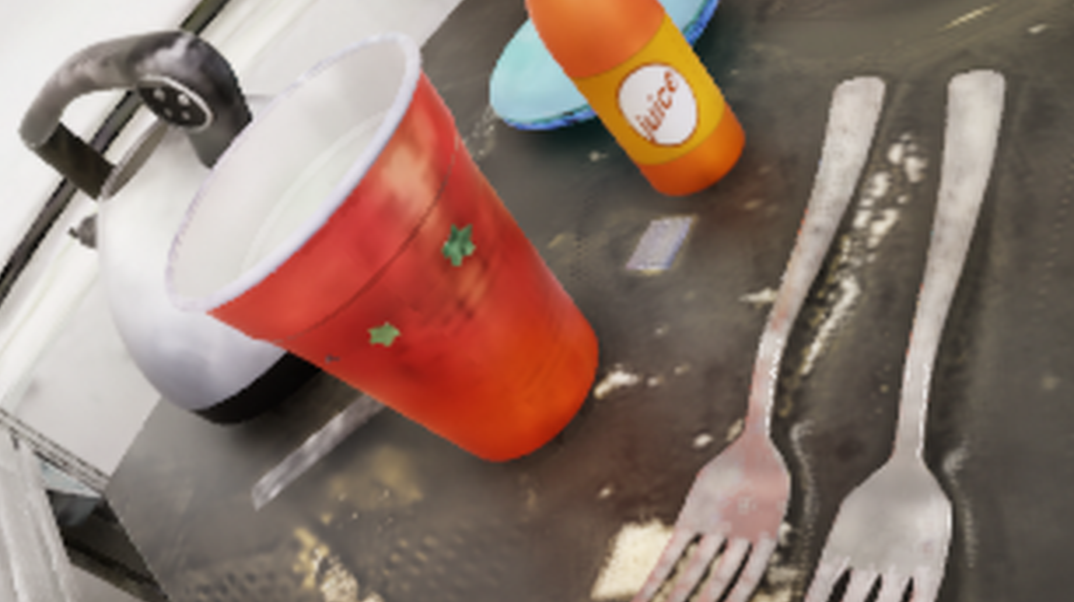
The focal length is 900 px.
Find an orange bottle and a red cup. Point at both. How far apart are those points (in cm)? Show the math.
Orange bottle: pixel (596, 26), depth ≈ 21.6 cm
Red cup: pixel (267, 243), depth ≈ 22.2 cm
Offset across the image ≈ 10.1 cm
Depth offset = 22.2 − 21.6 = 0.6 cm
Total distance = √(offset across the image² + depth offset²) = √(10.1² + 0.6²) = 10.1 cm
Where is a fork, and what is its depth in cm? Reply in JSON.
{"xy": [753, 481], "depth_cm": 19.7}
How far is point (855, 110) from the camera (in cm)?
24.4
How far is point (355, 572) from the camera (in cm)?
25.6
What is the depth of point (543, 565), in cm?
21.9
